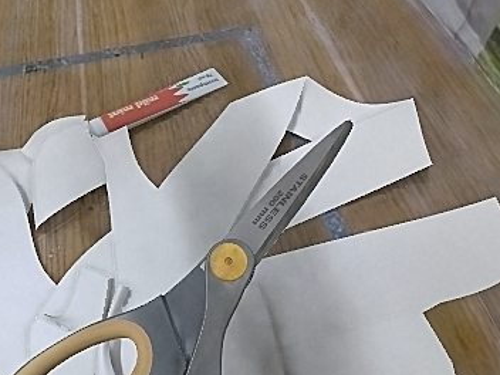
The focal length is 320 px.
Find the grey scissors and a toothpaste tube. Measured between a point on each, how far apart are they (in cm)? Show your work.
Grey scissors: at (195, 307), depth ~ 12.2 cm
Toothpaste tube: at (145, 114), depth ~ 38.8 cm
Difference in the image plane ~ 16.7 cm
Depth difference = 38.8 - 12.2 = 26.6 cm
Total distance = sqrt(difference in the image plane**2 + depth difference**2) = sqrt(16.7**2 + 26.6**2) = 31.4 cm
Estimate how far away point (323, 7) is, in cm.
49.5
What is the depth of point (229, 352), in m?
0.249
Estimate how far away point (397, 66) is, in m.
0.438
